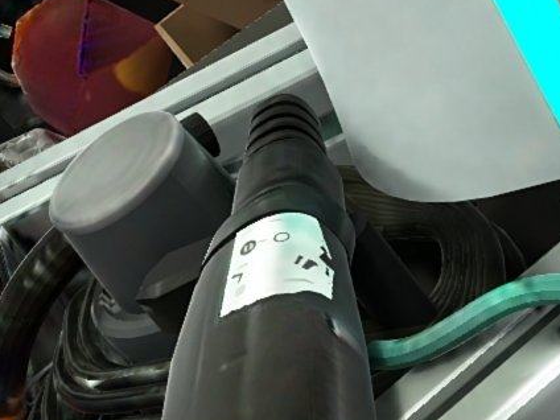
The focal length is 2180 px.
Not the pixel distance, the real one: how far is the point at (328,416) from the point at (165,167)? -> The actual distance between the point at (328,416) and the point at (165,167) is close to 0.131 m.
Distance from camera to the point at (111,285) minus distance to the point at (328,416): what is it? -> From the viewpoint, the point at (111,285) is farther than the point at (328,416) by approximately 0.132 m.
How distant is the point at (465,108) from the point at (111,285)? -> Between the point at (111,285) and the point at (465,108), the distance is 0.115 m.
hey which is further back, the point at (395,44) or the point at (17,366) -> In this photo, of the point at (395,44) and the point at (17,366), the more distant one is the point at (17,366).
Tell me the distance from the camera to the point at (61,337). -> The camera sees the point at (61,337) at a depth of 0.575 m.
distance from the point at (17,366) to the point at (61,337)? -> From the point at (17,366) to the point at (61,337) it is 0.021 m.
